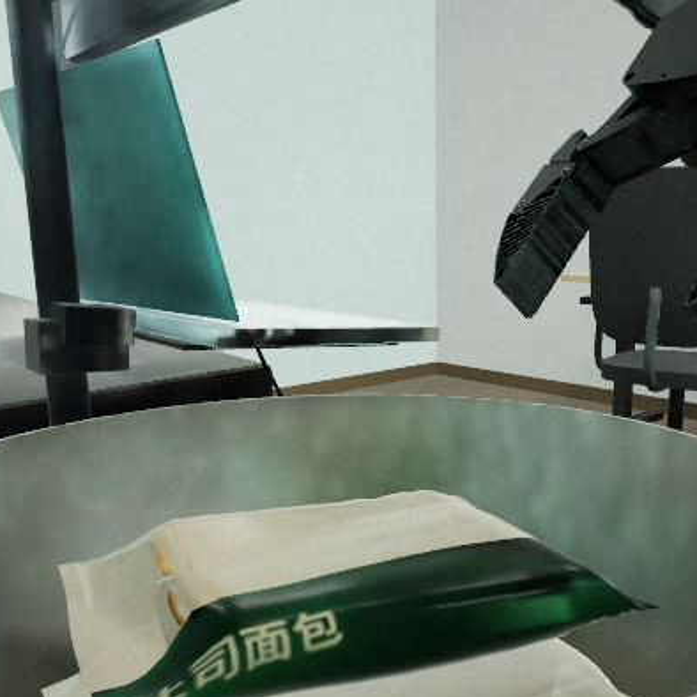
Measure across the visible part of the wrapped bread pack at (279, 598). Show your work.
Actual span ≈ 13.9 cm
Edge pixels: (72, 638), (551, 547)
Span in pixels = √((551 - 72)² + (638 - 547)²) = 488 px
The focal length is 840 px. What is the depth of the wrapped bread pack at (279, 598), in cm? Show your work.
Depth = focal length · actual span / span in pixels = 840 · 13.9 / 488 = 23.9 cm
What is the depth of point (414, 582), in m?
0.227
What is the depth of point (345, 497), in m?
0.393
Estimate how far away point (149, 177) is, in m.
0.794
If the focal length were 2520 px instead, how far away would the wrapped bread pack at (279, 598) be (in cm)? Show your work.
Depth = focal length · actual span / span in pixels = 2520 · 13.9 / 488 = 71.8 cm
